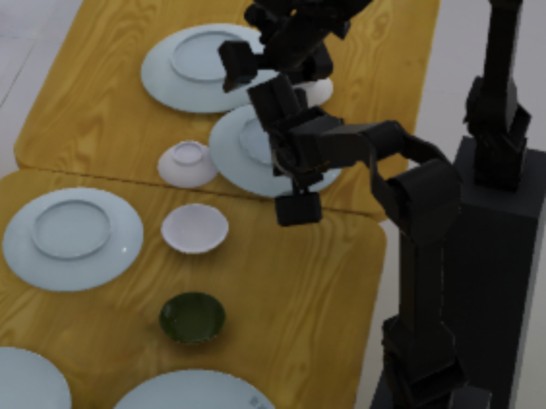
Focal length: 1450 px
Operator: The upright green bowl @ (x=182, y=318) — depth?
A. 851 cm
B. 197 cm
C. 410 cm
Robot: B. 197 cm
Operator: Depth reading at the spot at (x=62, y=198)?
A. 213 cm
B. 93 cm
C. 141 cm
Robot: A. 213 cm
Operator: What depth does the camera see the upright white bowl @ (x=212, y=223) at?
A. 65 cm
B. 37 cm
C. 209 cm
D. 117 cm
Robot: C. 209 cm
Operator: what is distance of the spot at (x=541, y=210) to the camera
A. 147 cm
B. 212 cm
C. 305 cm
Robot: B. 212 cm
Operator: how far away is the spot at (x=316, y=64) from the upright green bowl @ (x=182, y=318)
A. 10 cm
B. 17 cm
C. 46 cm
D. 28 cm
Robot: C. 46 cm
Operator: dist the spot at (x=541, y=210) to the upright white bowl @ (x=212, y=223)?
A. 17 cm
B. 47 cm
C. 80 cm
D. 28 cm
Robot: B. 47 cm
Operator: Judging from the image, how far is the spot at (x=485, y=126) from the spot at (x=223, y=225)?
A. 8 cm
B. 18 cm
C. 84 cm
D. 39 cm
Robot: D. 39 cm
